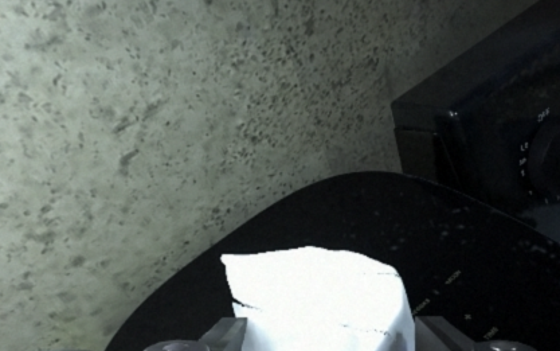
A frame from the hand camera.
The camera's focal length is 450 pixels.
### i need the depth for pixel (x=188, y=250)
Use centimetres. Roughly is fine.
33 cm.

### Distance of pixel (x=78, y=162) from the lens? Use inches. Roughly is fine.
11 in.

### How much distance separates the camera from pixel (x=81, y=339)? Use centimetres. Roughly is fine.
32 cm.

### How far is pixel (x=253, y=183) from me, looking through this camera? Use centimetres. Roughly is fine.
34 cm.

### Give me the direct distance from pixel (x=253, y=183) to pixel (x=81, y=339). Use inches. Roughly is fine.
6 in.

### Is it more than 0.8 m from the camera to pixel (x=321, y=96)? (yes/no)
No.

